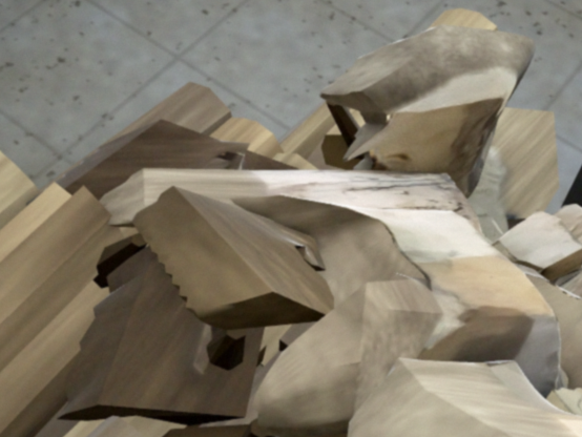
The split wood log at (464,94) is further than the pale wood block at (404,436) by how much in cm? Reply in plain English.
Subtracting the depth of the pale wood block at (404,436) from that of the split wood log at (464,94) gives 49.9 cm.
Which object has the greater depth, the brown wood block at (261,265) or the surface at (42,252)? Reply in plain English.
Looking at the brown wood block at (261,265) and the surface at (42,252), the one further back is the surface at (42,252).
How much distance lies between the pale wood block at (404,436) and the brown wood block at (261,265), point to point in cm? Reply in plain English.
The estimated distance from the brown wood block at (261,265) to the pale wood block at (404,436) is 32.3 cm.
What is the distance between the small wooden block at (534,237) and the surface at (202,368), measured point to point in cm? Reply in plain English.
Measured in 3D, the distance from the small wooden block at (534,237) to the surface at (202,368) is 48.2 cm.
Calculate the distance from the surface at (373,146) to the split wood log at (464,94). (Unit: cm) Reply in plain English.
The segment joining the surface at (373,146) and the split wood log at (464,94) has a length of 16.2 cm.
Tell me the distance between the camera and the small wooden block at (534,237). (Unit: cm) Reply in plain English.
The small wooden block at (534,237) sits 118.2 cm from the camera.
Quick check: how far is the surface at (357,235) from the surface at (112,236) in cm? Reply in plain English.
distance from the surface at (357,235) to the surface at (112,236) is roughly 37.1 cm
